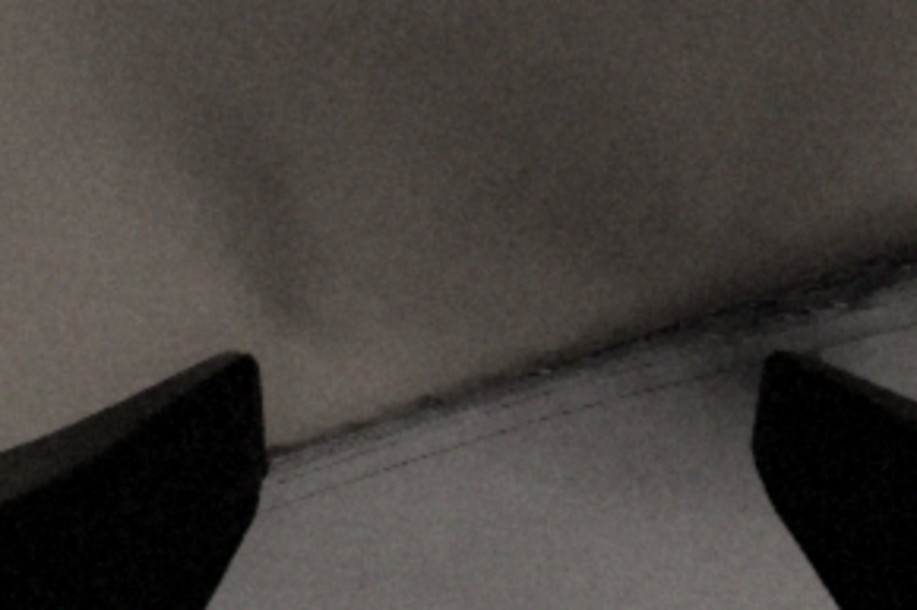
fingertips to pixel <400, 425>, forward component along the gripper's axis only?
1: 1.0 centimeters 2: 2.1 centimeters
2
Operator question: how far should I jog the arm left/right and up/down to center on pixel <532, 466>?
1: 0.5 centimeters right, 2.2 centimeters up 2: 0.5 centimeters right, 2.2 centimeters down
2
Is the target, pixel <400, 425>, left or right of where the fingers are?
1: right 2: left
2
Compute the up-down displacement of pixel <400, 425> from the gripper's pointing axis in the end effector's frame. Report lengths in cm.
1.4 centimeters down.
